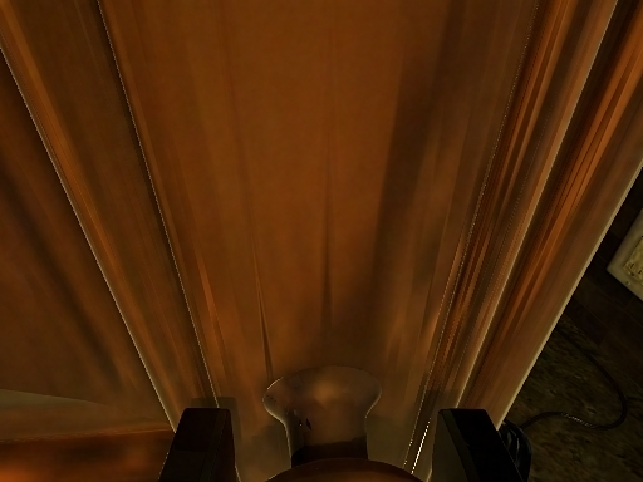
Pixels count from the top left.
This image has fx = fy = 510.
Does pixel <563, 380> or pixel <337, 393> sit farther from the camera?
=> pixel <563, 380>
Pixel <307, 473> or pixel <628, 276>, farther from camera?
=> pixel <628, 276>
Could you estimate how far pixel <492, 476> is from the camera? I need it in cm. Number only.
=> 6.2
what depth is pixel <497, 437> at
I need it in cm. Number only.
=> 6.8
